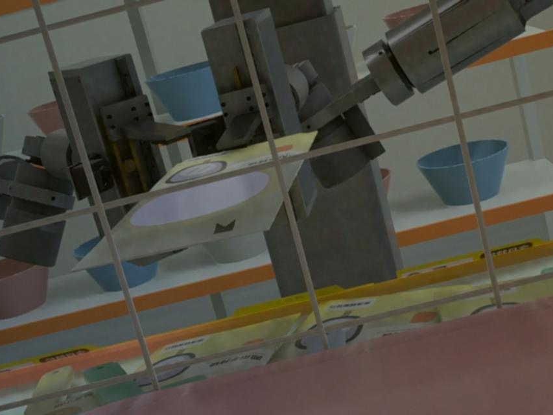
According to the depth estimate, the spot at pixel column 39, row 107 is 246.5 centimetres from the camera.
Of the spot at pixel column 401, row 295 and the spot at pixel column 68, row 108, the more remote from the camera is the spot at pixel column 401, row 295.
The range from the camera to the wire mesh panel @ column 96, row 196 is 35.3 centimetres.
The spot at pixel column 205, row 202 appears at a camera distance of 56.1 centimetres.
